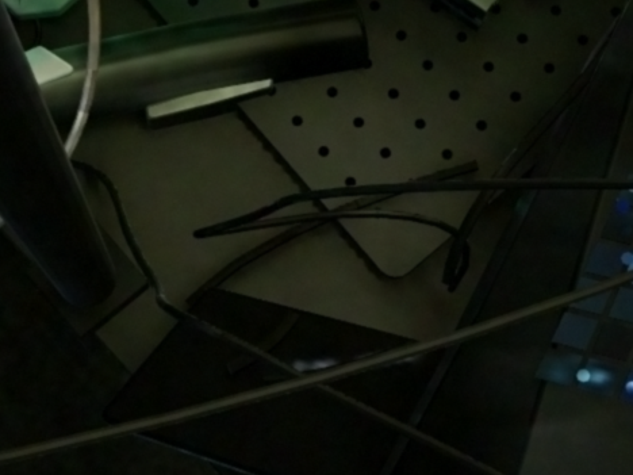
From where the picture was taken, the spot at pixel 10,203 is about 0.460 metres away.
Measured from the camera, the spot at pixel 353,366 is 0.414 metres away.
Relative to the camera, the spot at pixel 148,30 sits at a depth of 0.759 metres.
